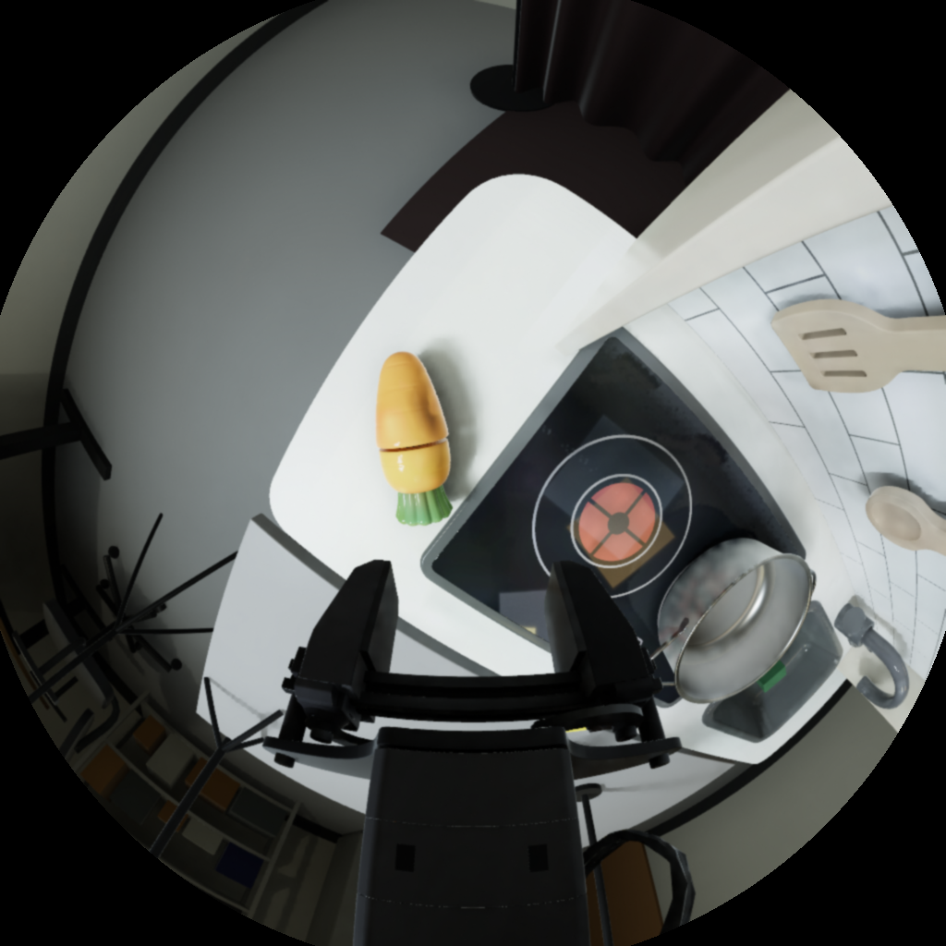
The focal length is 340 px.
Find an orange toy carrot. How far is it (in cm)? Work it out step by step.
Pixel: (408, 415)
Edge pixels: (404, 351), (419, 524)
Size in pixels = √((419 − 404)² + (524 − 351)²) = 174 px
Real size ≈ 8.6 cm
Distance from the camera = focal length × real size / size in pixels = 340 × 8.6 / 174 = 16.8 cm
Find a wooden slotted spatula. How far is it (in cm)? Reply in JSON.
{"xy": [831, 358], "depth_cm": 7.0}
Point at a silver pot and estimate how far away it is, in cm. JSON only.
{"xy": [758, 589], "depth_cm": 19.9}
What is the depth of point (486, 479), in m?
0.192
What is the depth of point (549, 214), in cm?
16.1
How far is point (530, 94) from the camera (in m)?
0.518
